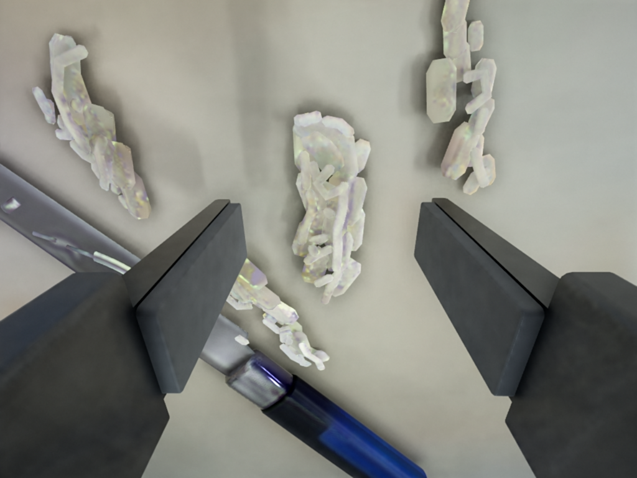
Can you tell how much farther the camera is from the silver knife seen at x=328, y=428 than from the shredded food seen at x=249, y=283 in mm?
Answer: About 25 mm further away.
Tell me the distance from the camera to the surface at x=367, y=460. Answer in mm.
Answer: Looks like 153 mm.
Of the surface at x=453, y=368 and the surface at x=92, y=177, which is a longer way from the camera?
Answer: The more distant is the surface at x=453, y=368.
